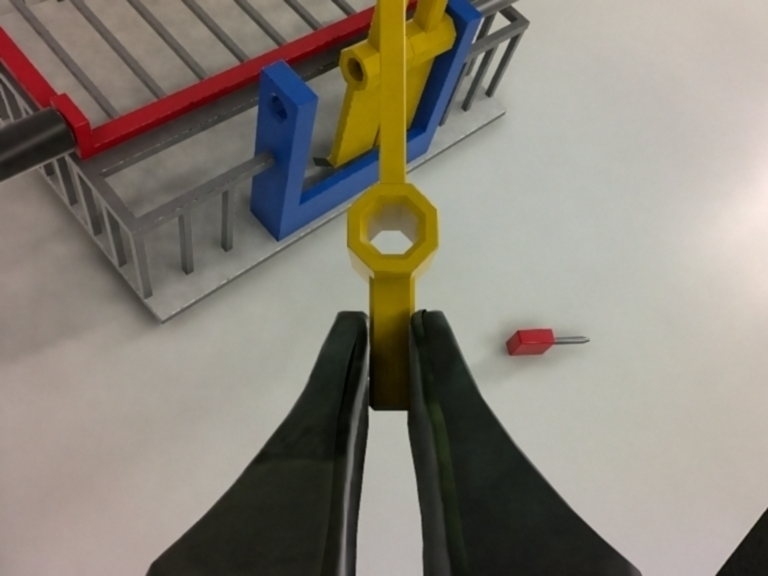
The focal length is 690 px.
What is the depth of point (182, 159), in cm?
33.5
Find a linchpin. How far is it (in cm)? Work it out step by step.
Pixel: (524, 345)
Edges: (506, 343), (589, 339)
Apparent size = √((589 - 506)² + (343 - 339)²) = 83 px
Actual size ≈ 4.2 cm
Distance = focal length × actual size / apparent size = 690 × 4.2 / 83 = 34.9 cm
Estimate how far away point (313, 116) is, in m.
0.259
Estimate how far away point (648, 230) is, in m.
0.391
